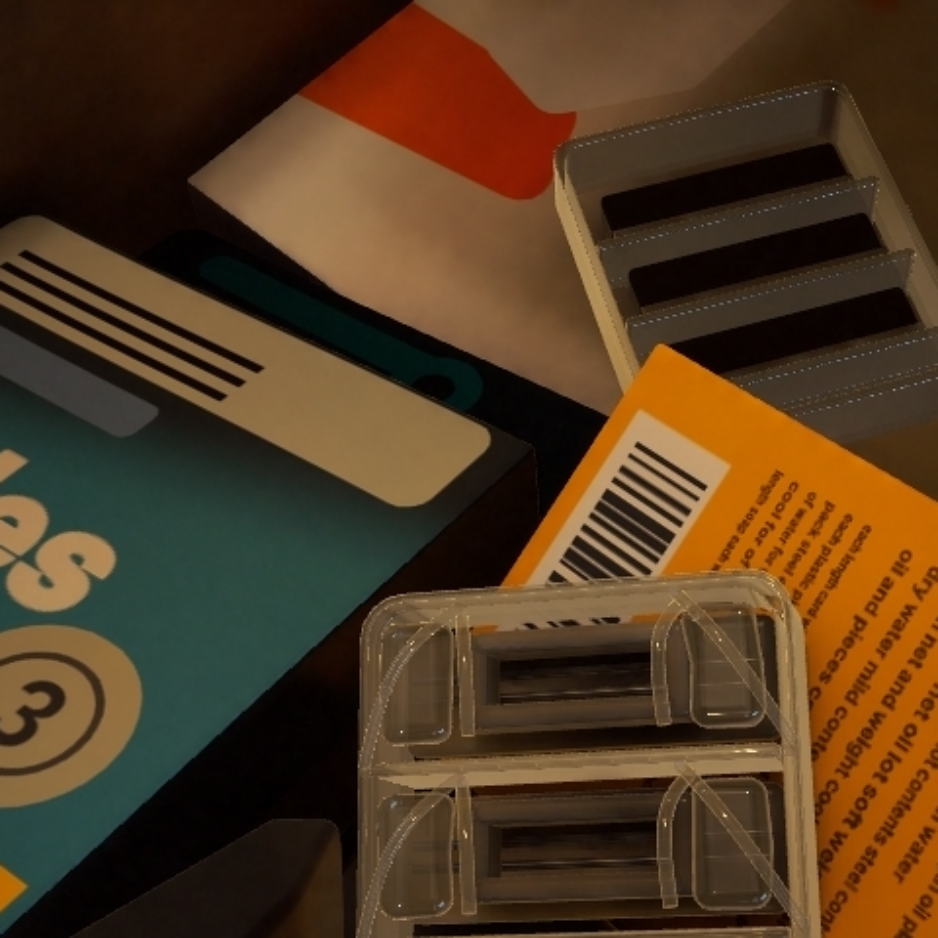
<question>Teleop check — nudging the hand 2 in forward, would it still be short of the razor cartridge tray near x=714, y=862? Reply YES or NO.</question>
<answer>NO</answer>
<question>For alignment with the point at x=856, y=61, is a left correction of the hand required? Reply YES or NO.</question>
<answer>NO</answer>
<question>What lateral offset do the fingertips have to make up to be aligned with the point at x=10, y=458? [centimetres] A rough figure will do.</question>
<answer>Maybe 7 cm left.</answer>
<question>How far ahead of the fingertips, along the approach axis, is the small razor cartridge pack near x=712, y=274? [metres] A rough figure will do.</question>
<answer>Still 0.13 m.</answer>
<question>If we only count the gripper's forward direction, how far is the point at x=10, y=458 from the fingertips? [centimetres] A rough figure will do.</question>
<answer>9 cm.</answer>
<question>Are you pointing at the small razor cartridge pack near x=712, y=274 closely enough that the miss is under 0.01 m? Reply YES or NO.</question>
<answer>NO</answer>
